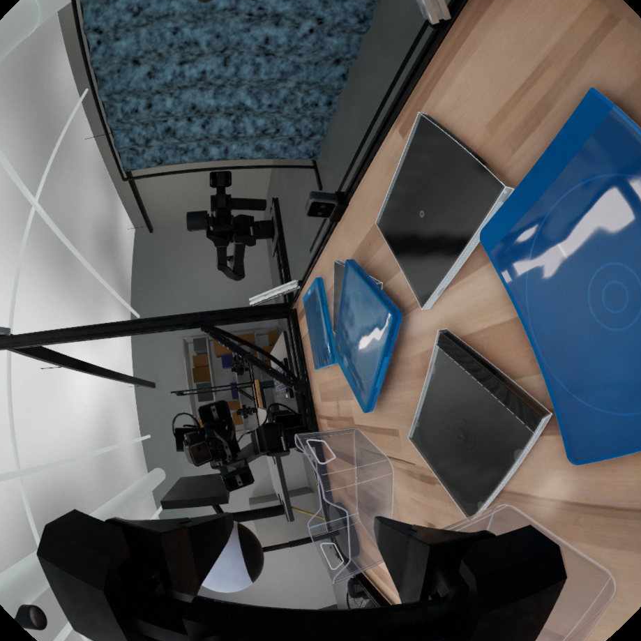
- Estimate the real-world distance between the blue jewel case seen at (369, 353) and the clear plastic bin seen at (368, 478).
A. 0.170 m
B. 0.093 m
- A.
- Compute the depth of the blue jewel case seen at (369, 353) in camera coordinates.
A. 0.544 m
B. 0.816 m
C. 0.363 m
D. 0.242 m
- C.
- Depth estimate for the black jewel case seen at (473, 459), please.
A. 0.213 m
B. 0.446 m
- A.
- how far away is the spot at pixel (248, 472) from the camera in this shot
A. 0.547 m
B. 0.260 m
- A.
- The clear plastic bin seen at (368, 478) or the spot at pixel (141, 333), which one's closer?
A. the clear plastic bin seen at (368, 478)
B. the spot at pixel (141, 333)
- A.
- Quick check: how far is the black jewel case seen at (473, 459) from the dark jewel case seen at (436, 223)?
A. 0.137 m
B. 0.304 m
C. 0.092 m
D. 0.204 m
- D.
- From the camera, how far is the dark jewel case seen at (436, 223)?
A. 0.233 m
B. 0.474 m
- A.
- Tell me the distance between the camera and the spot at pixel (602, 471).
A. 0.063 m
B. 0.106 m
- B.
